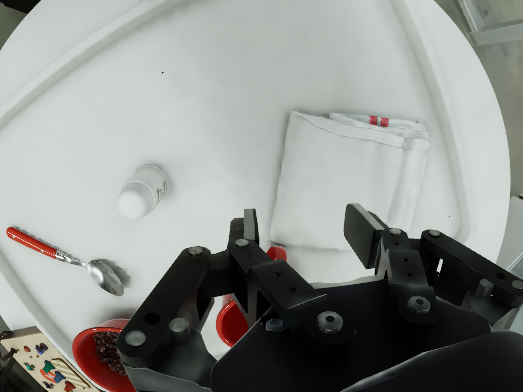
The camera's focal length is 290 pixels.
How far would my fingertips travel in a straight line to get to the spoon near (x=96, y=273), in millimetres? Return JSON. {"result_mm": 296}
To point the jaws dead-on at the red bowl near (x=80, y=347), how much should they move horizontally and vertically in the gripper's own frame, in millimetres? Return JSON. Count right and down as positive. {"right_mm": -251, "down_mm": 247}
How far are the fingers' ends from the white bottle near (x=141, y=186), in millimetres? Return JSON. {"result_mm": 151}
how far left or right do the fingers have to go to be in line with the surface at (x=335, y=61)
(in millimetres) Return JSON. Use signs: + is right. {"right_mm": 67}
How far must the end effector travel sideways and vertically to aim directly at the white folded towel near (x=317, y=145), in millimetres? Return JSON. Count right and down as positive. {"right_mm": 46, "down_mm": -17}
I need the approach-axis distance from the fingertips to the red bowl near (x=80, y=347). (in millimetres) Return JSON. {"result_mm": 84}
